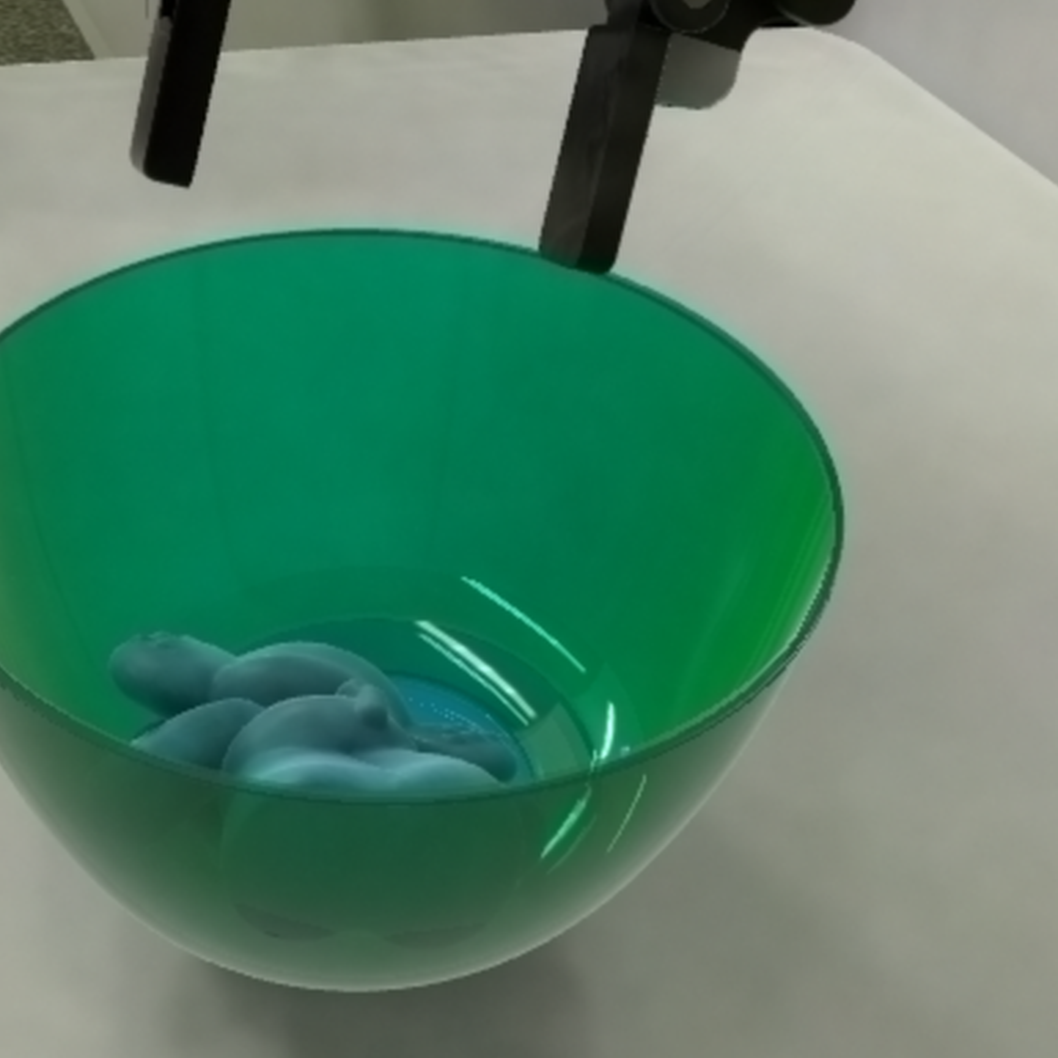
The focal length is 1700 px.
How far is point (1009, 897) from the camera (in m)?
0.331
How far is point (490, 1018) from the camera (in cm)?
29.0
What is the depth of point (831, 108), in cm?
64.7
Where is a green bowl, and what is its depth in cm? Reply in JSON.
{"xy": [399, 399], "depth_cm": 35.7}
